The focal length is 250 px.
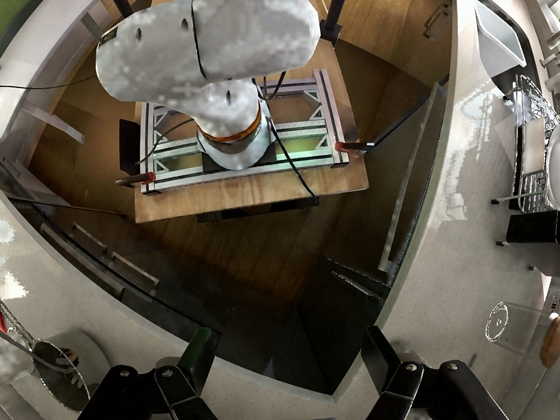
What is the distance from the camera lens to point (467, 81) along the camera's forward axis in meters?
0.464

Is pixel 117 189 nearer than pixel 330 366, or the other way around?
pixel 330 366

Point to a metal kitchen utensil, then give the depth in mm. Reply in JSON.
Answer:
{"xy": [65, 370], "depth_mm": 288}

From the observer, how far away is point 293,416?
1.226 ft

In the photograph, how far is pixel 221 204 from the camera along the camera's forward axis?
0.576 m

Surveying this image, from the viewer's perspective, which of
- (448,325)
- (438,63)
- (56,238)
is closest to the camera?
(448,325)

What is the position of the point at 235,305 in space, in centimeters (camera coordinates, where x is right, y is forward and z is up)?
(-15.6, 81.1, -33.4)

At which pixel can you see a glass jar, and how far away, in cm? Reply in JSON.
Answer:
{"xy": [517, 320], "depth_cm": 32.2}

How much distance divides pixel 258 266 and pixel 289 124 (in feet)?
2.948

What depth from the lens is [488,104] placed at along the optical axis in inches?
18.18

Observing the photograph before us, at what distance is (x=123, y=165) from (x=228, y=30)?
517mm

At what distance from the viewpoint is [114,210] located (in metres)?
1.280

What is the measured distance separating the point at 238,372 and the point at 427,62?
44.33 inches

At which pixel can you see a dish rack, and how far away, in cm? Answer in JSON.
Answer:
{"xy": [532, 140], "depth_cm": 32.7}

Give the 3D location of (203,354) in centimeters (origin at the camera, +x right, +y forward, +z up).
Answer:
(-3.8, 10.3, -7.1)

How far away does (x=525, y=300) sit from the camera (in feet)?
1.373

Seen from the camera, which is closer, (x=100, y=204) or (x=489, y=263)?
(x=489, y=263)

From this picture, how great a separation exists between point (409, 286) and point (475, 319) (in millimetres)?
236

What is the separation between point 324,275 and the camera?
97.0 cm

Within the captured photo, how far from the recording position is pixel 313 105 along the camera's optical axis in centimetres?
60.8
